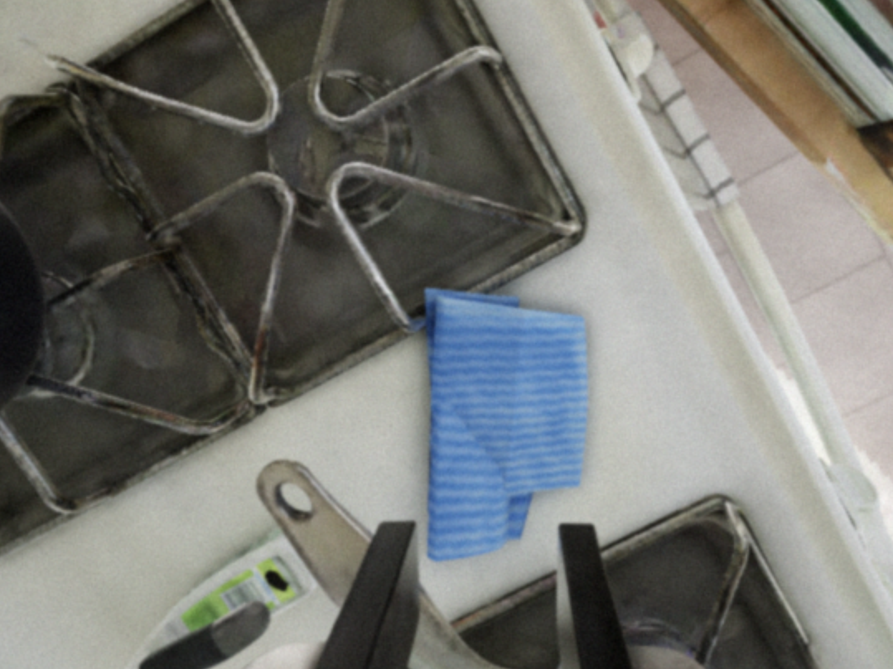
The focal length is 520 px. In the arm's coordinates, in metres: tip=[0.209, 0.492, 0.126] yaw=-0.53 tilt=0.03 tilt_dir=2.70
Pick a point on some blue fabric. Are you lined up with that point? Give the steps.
Blue fabric: pixel (491, 481)
Spot straight below the gripper: (513, 337)
Offset right in the picture ≈ -0.012 m
Offset up in the picture ≈ -0.084 m
Picture right, in the arm's axes = (cos(yaw), sin(yaw)) = (cos(-0.53), sin(-0.53)) = (0.863, -0.506)
Picture up, in the arm's axes = (-sin(yaw), cos(yaw)) = (0.506, 0.863)
Move = offset right × picture right + offset up × picture up = -0.012 × (0.863, -0.506) + (-0.084) × (0.506, 0.863) = (-0.053, -0.066) m
New position = tip + move = (0.209, 0.492) + (-0.053, -0.066) = (0.156, 0.426) m
Distance to move = √((-0.053)² + (-0.066)²) = 0.085 m
Lined up (within 0.02 m)? 0.085 ≥ 0.02, so no
